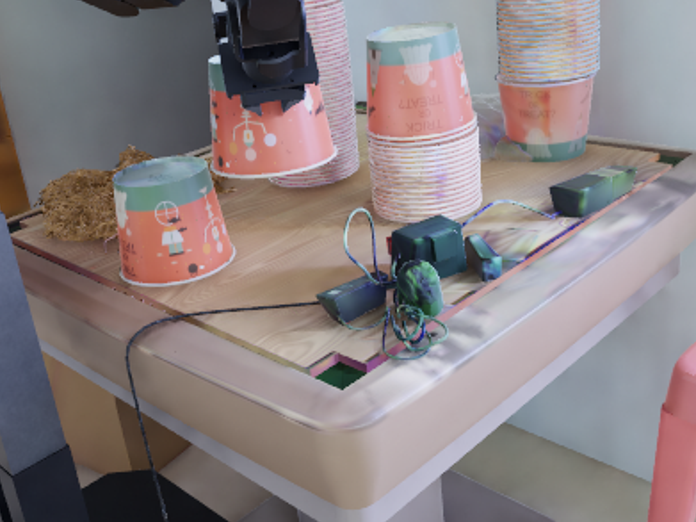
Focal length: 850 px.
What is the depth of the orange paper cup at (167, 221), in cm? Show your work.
Real span ≈ 14.0 cm
Opposite edges: (117, 225), (222, 217)
Span in the image = √((222 − 117)² + (225 − 217)²) = 105 px
Distance from the camera = focal length × real span / span in the image = 850 × 14.0 / 105 = 113.3 cm
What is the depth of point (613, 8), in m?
1.484
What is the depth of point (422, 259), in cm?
102.0
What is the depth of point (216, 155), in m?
1.055
